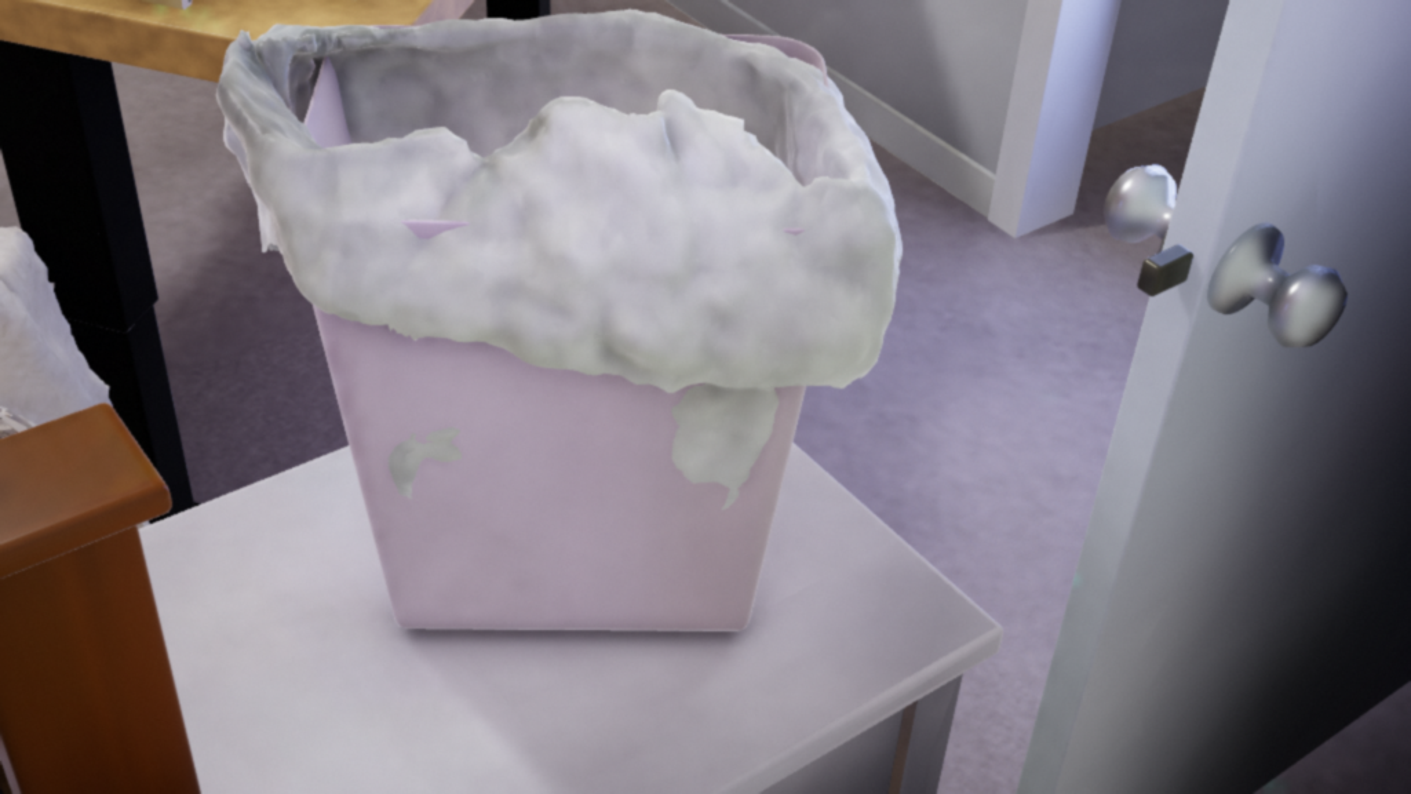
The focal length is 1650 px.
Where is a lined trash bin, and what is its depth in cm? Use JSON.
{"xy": [557, 275], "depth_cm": 65.1}
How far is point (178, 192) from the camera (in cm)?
240.1
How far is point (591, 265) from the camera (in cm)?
64.9
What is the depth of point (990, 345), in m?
2.208
